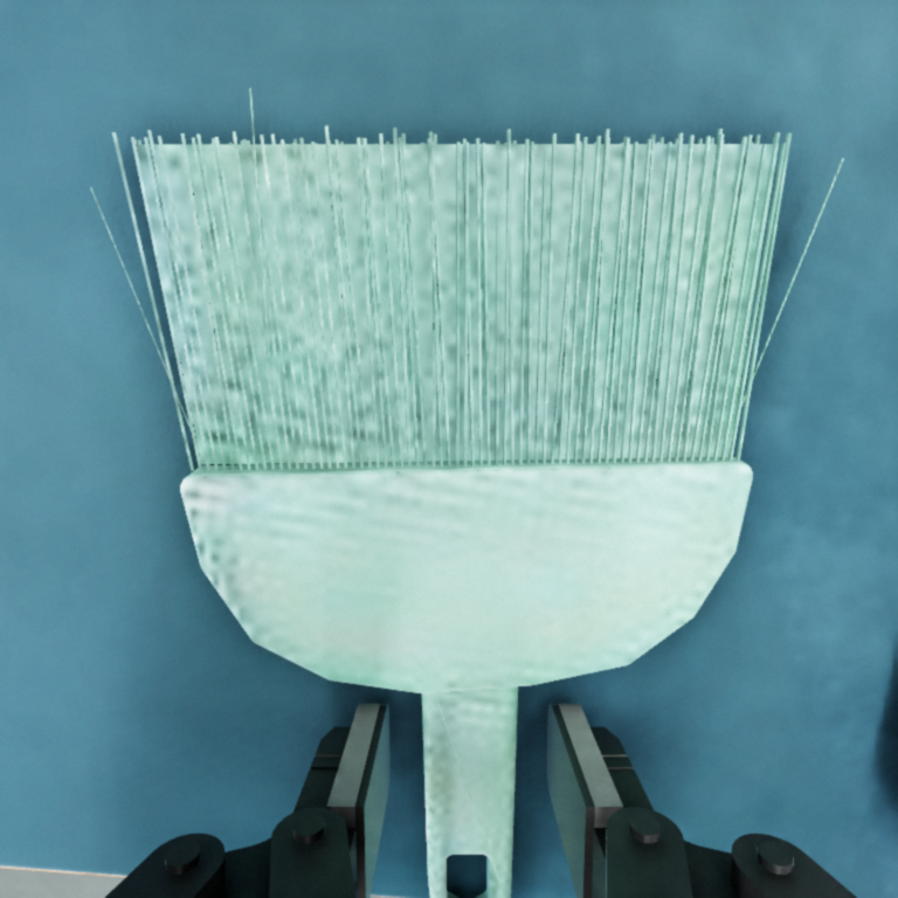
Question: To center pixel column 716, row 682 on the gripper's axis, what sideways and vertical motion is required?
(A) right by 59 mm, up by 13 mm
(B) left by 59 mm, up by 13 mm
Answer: (A)

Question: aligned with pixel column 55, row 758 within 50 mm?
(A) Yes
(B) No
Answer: (B)

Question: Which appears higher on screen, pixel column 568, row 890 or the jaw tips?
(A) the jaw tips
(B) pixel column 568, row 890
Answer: (A)

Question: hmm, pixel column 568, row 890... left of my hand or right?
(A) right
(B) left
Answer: (A)

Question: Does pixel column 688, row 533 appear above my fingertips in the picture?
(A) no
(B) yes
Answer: (B)

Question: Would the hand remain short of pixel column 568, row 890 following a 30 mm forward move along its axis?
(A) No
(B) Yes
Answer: (A)

